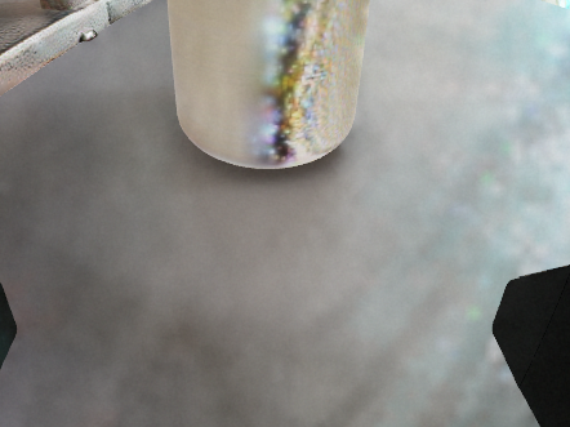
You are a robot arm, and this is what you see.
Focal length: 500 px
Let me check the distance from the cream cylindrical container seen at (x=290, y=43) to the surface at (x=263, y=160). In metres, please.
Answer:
0.045
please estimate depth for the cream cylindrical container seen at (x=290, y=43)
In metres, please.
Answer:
0.145
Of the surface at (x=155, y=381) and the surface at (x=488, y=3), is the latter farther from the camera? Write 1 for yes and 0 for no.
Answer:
1
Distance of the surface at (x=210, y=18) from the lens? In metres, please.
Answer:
0.143
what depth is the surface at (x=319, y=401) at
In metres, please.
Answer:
0.119
